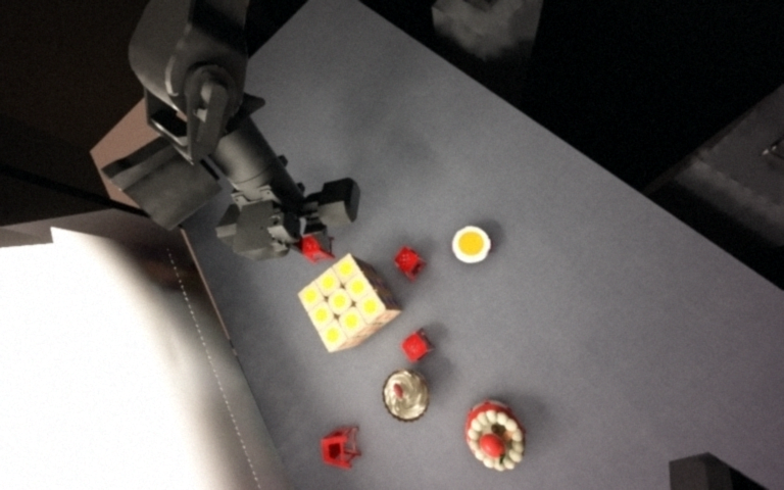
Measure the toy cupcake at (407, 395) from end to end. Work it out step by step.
Actual size: about 5.8 cm
Opposite edges: (383, 395), (429, 395)
Apparent size = 429 - 383 = 46 px
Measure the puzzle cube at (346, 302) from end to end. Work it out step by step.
Actual size: about 11.0 cm
Opposite edges: (314, 325), (381, 279)
Apparent size = sqrt((381 - 314)^2 + (325 - 279)^2) = 81 px
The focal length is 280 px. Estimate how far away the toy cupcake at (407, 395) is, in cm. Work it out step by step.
Distance from the camera = focal length * actual size / apparent size = 280 * 5.8 / 46 = 35.3 cm
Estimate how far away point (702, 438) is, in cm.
29.7
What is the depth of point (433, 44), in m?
1.443
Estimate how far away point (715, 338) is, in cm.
31.3
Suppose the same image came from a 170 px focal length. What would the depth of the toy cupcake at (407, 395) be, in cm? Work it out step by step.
Distance from the camera = focal length * actual size / apparent size = 170 * 5.8 / 46 = 21.4 cm
